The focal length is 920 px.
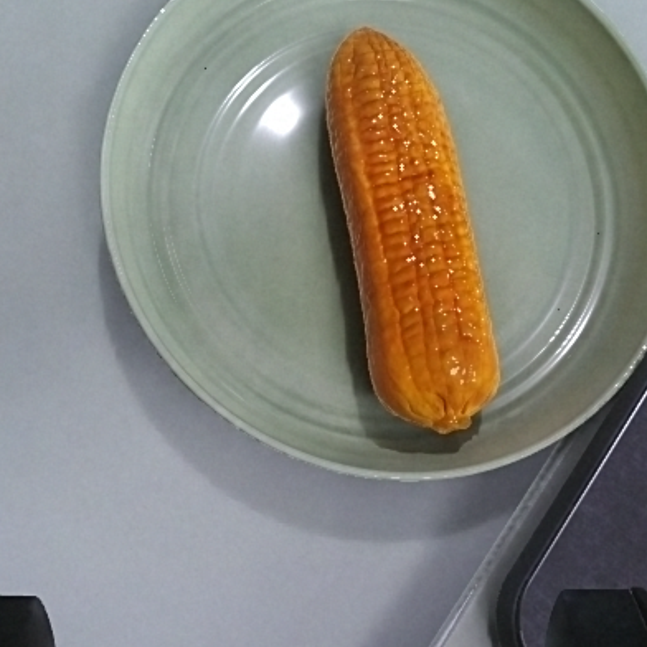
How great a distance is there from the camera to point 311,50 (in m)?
0.33

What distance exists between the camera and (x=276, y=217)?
31.3 cm

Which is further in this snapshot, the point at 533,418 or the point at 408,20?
the point at 408,20

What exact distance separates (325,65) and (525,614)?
195mm

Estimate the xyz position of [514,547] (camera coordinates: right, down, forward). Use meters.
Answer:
(0.059, 0.070, 0.290)

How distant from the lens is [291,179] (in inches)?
12.46

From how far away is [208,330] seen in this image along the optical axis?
0.985 ft

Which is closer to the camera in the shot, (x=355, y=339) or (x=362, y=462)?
(x=362, y=462)

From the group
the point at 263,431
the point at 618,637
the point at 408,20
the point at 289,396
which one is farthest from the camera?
the point at 408,20

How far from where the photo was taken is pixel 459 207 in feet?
0.94

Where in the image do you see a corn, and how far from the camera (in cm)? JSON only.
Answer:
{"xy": [431, 319], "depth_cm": 27.4}

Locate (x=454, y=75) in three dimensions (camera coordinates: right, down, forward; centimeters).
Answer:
(4.8, -9.1, 33.5)

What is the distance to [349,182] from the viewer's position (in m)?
0.29

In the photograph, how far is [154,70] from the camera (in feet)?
0.99

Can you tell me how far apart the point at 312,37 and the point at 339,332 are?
10.8 cm

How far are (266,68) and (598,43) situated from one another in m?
0.12

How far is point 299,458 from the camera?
0.28m

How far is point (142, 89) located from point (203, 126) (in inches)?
1.02
